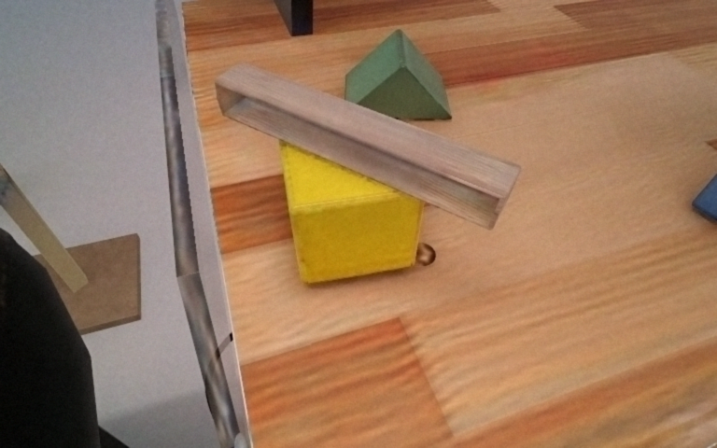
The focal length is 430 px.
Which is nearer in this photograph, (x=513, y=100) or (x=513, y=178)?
(x=513, y=178)

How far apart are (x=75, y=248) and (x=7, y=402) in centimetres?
60.1

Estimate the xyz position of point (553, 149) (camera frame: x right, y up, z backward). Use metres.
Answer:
(0.068, 0.026, -0.150)

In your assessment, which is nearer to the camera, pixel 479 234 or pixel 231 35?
pixel 479 234

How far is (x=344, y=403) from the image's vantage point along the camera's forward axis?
0.297ft

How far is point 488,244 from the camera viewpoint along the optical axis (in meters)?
0.121

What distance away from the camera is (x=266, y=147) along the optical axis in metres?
0.147

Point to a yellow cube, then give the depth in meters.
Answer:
[336,210], 0.090 meters

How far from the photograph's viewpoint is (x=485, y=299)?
10.9 cm

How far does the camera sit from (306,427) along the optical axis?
0.287 ft

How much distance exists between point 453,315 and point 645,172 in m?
0.091

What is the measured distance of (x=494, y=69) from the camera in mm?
187

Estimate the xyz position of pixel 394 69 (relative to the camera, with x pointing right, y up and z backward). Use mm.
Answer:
(12, 53, -147)

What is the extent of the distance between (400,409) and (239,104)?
82 millimetres

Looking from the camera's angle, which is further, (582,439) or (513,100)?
(513,100)

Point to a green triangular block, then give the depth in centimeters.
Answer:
[397,94], 15.2 centimeters

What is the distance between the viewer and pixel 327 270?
105 mm

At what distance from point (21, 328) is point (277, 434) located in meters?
0.310

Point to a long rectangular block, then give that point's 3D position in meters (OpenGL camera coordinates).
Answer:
[245,98], at (-0.029, 0.032, -0.111)

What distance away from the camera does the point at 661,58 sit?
0.198 meters
